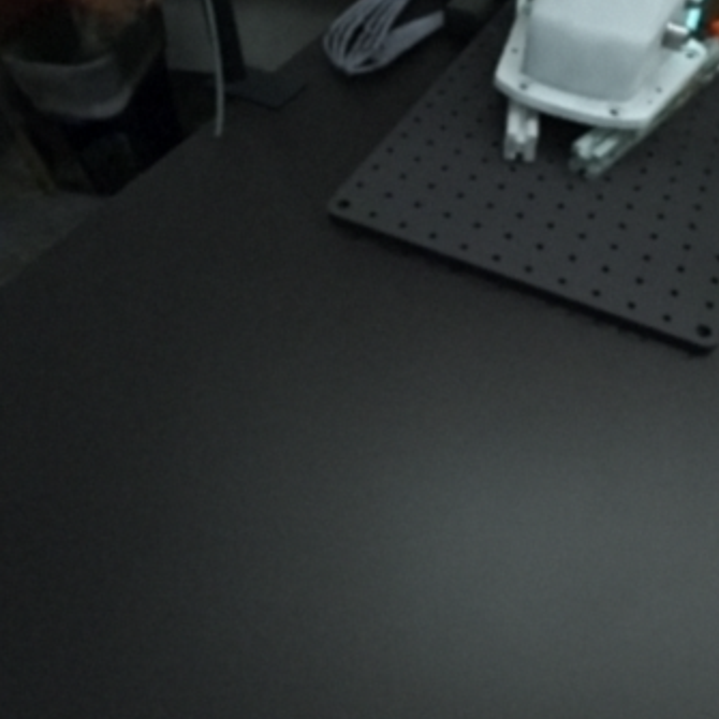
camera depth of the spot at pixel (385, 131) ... 58.0cm.
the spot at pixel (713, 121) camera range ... 54.2cm.
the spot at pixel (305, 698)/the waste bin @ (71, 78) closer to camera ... The spot at pixel (305, 698).
